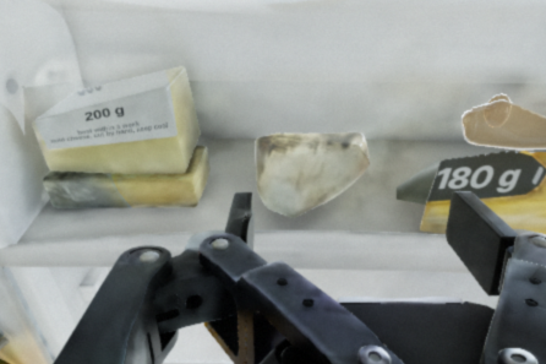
Query: Fingertips: closer than 70mm to the cheese at column 149, row 195? (yes/no)
Result: No.
Query: Fingertips: closer than 180mm to point column 506, row 183? (yes/no)
Result: Yes.
Query: Fingertips: closer than 160mm to point column 445, row 246? (yes/no)
Result: Yes.
